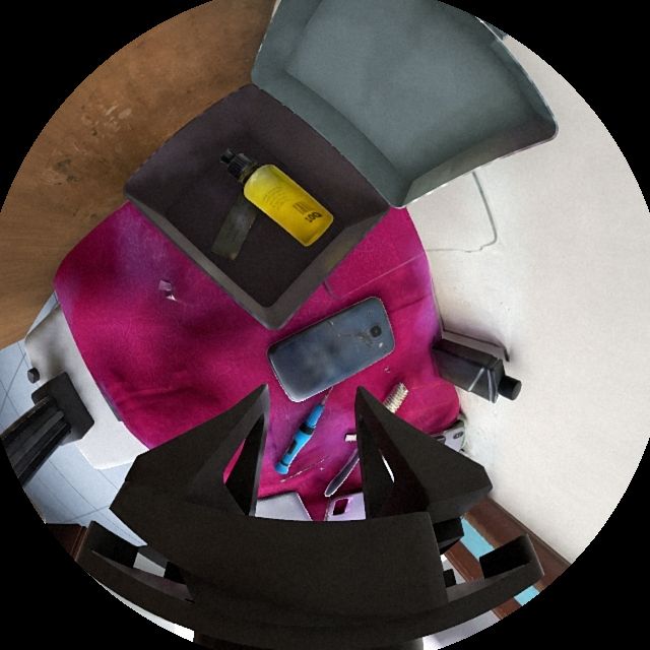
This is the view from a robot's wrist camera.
Relative to the jaws, the side-to-side position of the yellow bottle seen at (280, 207) is 25mm to the left.
Measured left/right from the fingertips, the dark blue phone seen at (356, 336) sits 39mm to the right.
In the wrist camera view, aligning the jaws with the toothbrush seen at (352, 461) takes a move of 42mm to the right and 181mm down.
To face the flat rectangular strip head-on, the hand should translate 69mm to the left and 70mm up.
Relative to the jaws and in their own frame, the blue screwdriver is 16mm to the left, 116mm down and 67mm forward.
Given the black bottle seen at (457, 371) and point (360, 252), the closer one to the gripper is point (360, 252).
Measured against the claw, point (121, 251) lies left.
Relative to where the jaws point in the wrist view, the yellow bottle seen at (280, 207) is 92mm up.
